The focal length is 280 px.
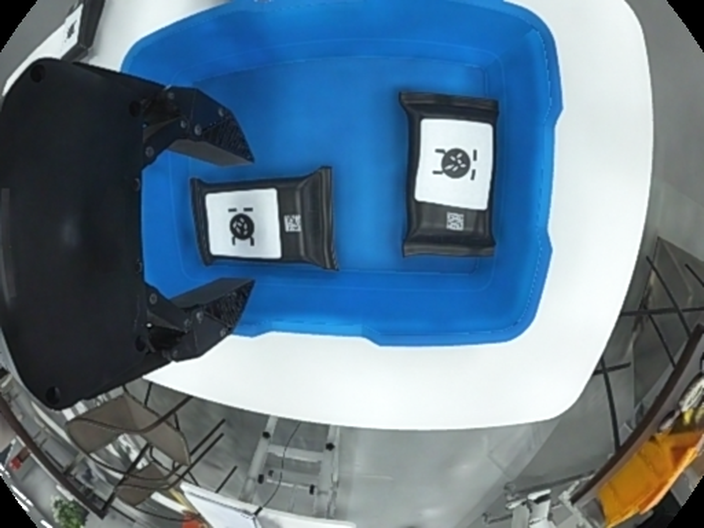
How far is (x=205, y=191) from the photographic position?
0.680ft

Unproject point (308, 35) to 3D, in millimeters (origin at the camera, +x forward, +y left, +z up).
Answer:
(157, 32, 167)

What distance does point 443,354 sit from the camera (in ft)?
0.904

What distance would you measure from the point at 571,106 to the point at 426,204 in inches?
7.40

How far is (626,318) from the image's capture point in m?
1.019

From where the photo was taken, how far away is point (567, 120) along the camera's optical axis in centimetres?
18.8

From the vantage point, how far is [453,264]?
0.791ft

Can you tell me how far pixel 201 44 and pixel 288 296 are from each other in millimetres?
215

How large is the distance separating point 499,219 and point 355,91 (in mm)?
155

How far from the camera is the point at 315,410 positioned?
1.040 ft

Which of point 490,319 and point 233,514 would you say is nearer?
point 490,319

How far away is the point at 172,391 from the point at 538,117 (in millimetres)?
1998

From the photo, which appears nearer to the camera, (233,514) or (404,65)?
(404,65)

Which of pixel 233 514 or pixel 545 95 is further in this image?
pixel 233 514

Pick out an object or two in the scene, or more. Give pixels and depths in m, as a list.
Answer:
- chair (146, 488): 0.909 m
- black packet (255, 235): 0.218 m

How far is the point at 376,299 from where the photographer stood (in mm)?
215

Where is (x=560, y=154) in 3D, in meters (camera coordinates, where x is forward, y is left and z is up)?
(0.200, -0.195, 0.102)

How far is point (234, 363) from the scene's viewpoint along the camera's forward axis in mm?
304
